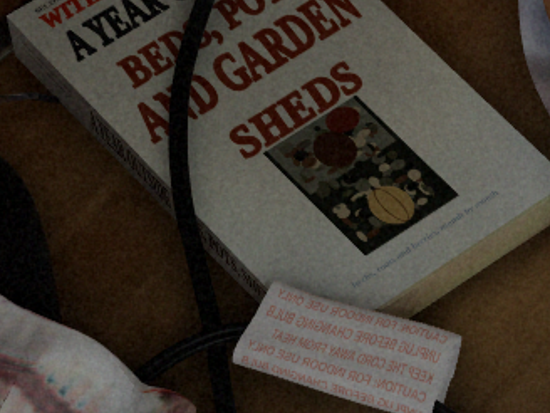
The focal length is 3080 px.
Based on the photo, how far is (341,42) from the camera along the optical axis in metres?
1.051

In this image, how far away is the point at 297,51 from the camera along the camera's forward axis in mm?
1050

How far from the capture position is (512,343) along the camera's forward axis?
0.994 m

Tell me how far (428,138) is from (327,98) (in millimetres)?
38

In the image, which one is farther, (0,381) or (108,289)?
(108,289)

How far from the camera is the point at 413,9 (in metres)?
1.091

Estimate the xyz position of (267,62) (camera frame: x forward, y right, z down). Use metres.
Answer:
(1.048, -0.003, -0.049)

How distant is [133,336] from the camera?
3.288 feet

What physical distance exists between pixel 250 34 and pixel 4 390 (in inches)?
6.86

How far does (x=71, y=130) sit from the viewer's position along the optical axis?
106.1 centimetres

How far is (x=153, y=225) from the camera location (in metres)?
1.032

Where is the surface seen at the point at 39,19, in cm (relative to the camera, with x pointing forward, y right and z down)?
(106.3, -8.1, -6.4)

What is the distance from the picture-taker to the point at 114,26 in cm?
106.0

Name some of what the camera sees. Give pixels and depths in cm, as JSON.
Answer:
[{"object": "black cable", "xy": [295, 353], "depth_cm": 97.1}]

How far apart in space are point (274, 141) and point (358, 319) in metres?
0.082

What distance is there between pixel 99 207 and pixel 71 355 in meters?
0.091
